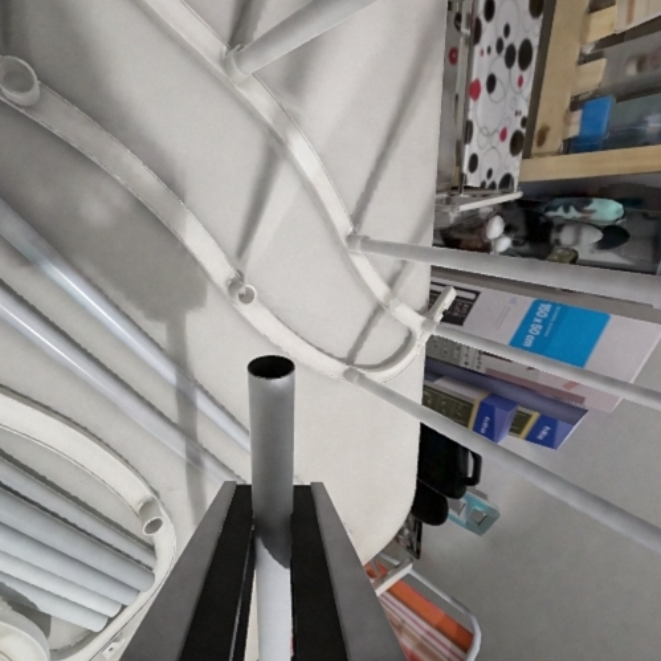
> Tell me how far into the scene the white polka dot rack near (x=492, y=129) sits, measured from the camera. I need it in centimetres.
69.9 centimeters
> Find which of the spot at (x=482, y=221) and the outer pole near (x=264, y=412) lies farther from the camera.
the spot at (x=482, y=221)
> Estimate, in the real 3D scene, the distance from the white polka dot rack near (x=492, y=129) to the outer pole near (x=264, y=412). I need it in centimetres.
83.0 centimeters
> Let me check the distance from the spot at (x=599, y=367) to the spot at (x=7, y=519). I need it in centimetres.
125.7 centimeters
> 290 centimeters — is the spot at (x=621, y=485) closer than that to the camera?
yes
